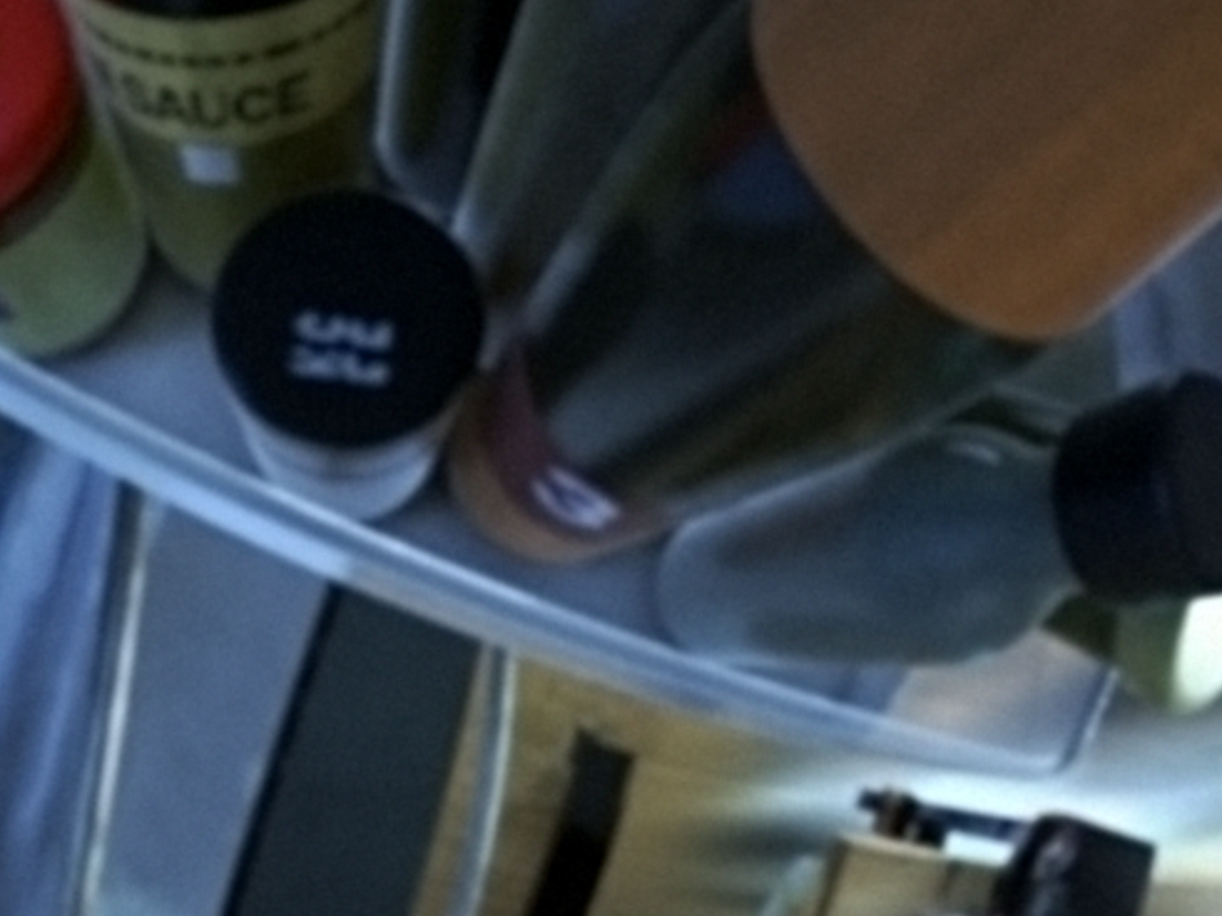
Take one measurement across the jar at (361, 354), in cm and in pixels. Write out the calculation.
Actual size ≈ 4.7 cm
Edge pixels: (214, 280), (459, 403)
Apparent size = √((459 - 214)² + (403 - 280)²) = 274 px
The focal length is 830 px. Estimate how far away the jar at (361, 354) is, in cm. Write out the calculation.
Depth = focal length · actual size / apparent size = 830 · 4.7 / 274 = 14.2 cm
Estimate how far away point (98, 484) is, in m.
0.339
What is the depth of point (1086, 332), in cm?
18.8
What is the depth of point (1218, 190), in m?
0.043
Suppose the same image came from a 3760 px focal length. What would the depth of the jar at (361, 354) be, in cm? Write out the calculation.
Depth = focal length · actual size / apparent size = 3760 · 4.7 / 274 = 64.5 cm
